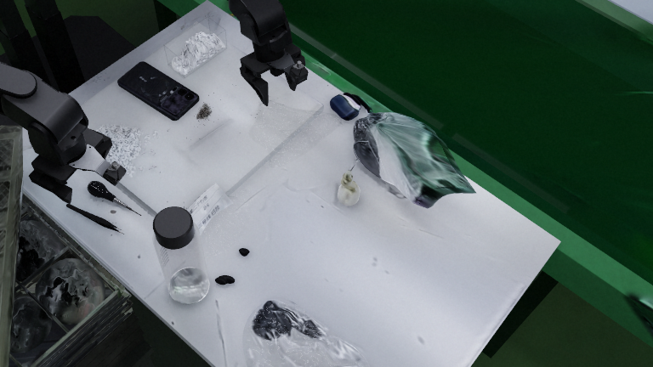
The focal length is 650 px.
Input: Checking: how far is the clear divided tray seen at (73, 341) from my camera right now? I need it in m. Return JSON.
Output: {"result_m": 1.07}
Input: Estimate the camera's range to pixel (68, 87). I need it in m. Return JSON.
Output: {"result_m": 1.84}
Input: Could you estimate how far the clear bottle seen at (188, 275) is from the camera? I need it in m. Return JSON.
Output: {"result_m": 1.03}
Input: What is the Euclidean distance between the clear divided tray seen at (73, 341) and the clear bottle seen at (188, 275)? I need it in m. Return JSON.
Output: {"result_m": 0.23}
